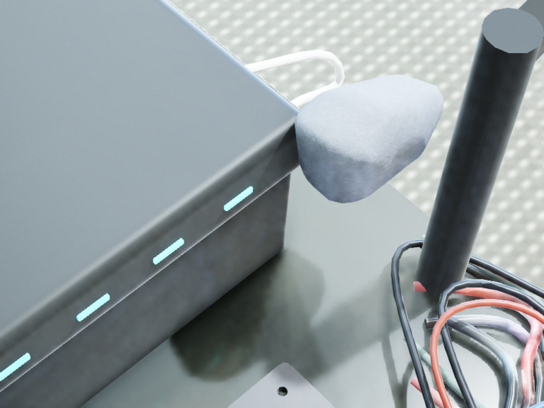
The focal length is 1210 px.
(1) Guess how far pixel 22,222 is from the lens.
Solution: 612 mm
(2) Work out how far pixel 273,149 is from the camera's viewpoint.
Solution: 652 mm
(3) Depth comparison between pixel 405,42 and pixel 31,64: which is farther?
Solution: pixel 405,42
(4) Pixel 238,194 closer than 1000 mm to the lens?
Solution: yes
(5) Guess how far pixel 335,336 is from the lens.
Solution: 734 mm
(6) What distance separates pixel 405,42 from pixel 31,64?
Solution: 1269 mm
(7) Estimate how far pixel 125,62 lies from pixel 22,222 in the physical scene.
Solution: 118 mm
